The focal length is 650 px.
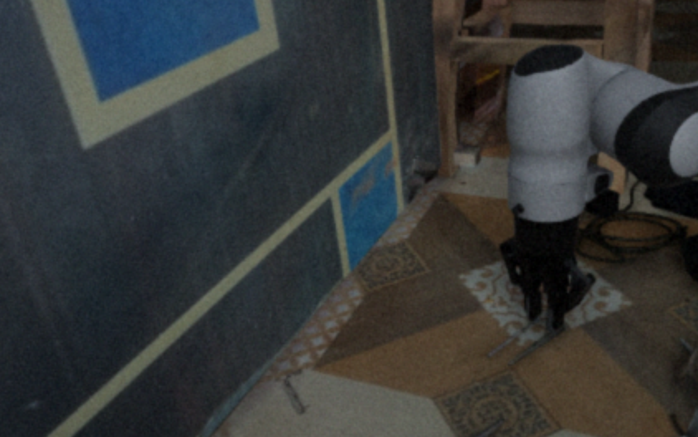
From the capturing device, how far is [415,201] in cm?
121.6

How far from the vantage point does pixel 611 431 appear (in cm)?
70.6

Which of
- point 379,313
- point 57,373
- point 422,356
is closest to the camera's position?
point 57,373

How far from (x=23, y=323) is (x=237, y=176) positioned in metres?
0.252

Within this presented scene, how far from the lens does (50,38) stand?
19.17 inches

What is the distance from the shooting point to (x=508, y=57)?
1091mm

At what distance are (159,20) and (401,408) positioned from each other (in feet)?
1.649

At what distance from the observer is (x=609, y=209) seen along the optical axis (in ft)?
2.416

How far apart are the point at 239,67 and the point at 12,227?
0.271 metres

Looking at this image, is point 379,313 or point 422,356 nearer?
point 422,356

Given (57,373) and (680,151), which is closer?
(57,373)

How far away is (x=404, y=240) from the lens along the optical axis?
110.4cm

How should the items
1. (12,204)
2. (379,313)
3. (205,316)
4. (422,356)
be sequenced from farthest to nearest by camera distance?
(379,313) → (422,356) → (205,316) → (12,204)

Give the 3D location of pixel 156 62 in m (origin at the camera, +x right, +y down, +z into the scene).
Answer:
(-0.162, -0.132, 0.573)

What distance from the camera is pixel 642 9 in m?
1.144

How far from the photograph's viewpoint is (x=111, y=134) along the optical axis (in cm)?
54.5

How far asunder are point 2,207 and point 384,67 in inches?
22.89

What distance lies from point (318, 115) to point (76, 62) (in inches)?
13.31

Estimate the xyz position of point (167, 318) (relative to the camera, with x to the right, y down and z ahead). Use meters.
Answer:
(-0.168, 0.094, 0.631)

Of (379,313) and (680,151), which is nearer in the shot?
(680,151)

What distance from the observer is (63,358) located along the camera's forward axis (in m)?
0.537

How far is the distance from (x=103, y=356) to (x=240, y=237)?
19.0cm

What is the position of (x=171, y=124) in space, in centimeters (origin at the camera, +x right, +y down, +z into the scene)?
(-15.6, -8.3, 59.8)
